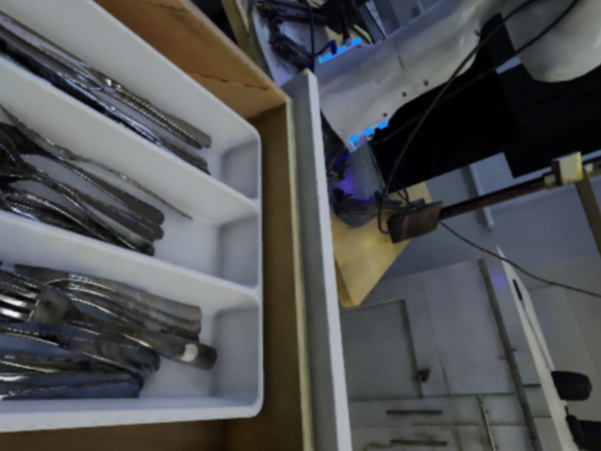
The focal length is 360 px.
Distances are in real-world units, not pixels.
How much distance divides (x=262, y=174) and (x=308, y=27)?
549 mm

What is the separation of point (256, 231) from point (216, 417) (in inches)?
6.55

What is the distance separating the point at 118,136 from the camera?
0.251 m

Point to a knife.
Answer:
[2,18]

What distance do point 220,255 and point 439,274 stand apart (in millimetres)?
895

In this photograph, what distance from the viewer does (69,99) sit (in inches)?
8.74

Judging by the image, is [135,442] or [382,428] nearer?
[135,442]

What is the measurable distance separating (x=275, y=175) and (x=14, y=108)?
224mm

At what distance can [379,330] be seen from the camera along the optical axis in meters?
1.154

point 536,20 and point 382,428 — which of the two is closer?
point 536,20

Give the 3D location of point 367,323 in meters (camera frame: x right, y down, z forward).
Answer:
(0.212, 0.322, 1.186)

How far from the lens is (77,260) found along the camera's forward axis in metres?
0.213

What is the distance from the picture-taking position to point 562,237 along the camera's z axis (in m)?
1.513

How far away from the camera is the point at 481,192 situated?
5.631 feet

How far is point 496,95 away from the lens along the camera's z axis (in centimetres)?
76.7

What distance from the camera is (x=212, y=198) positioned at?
1.086 ft

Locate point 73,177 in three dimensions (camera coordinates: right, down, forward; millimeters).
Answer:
(-173, -36, 257)

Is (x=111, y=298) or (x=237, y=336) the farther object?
(x=237, y=336)
